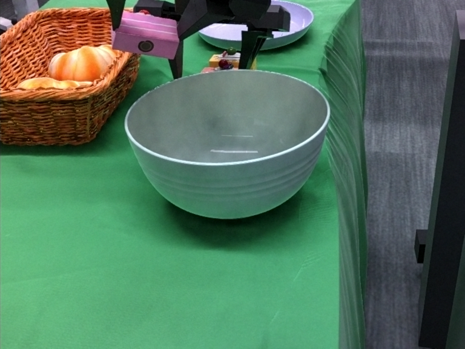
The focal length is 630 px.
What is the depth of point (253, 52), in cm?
77.8
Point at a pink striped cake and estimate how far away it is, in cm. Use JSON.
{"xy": [146, 27], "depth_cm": 61.8}
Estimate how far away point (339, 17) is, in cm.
109.9
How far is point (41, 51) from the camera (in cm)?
93.0
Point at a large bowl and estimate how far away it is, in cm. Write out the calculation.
Position in the image: (249, 164)
Endpoints: (130, 144), (322, 144)
Size in the image = 322 - 130 = 192 px
True size ≈ 17.3 cm
Distance = focal length × true size / size in the image = 630 × 17.3 / 192 = 56.8 cm
